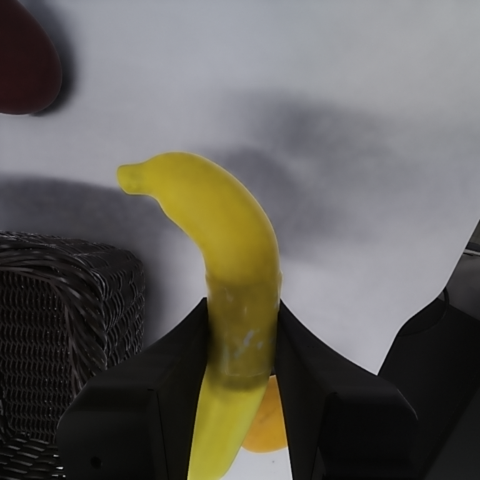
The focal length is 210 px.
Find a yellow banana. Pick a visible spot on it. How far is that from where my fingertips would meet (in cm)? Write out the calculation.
Where the fingertips would meet: pixel (241, 311), depth ≈ 11.6 cm
Yellow banana: pixel (244, 323), depth ≈ 8.2 cm
Forward = object depth - fingertip depth = 8.2 - 11.6 = -3.4 cm
Right of the fingertips ≈ 0.1 cm
Down from the fingertips ≈ -0.7 cm
Straight-line distance = √(forward² + right² + down²) = √((-3.4)² + 0.1² + (-0.7)²) = 3.5 cm
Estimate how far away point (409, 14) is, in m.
0.150
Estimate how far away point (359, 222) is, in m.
0.185
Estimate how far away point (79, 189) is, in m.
0.186
